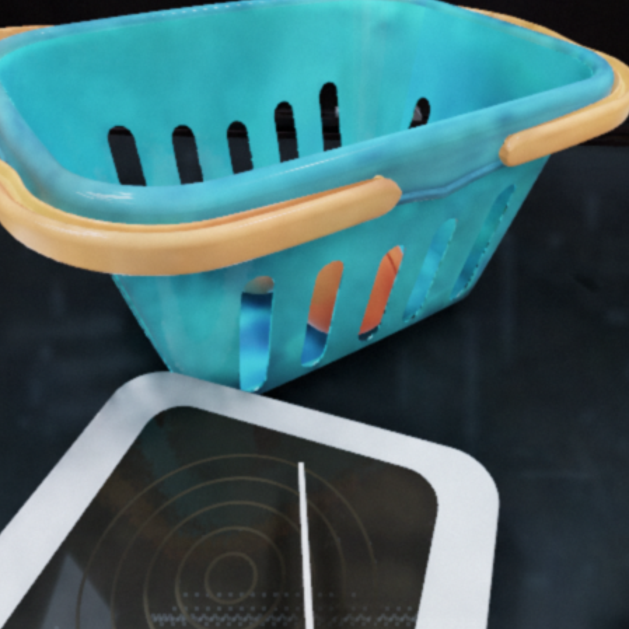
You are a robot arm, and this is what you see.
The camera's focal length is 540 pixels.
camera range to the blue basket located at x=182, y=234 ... 0.138 m
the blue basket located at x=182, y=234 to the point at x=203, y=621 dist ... 0.110 m
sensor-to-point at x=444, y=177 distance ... 0.187 m
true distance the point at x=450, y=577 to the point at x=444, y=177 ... 0.131 m
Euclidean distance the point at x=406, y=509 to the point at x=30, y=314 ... 0.235 m
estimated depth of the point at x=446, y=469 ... 0.191 m
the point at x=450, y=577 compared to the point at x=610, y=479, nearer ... the point at x=450, y=577
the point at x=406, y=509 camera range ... 0.179 m
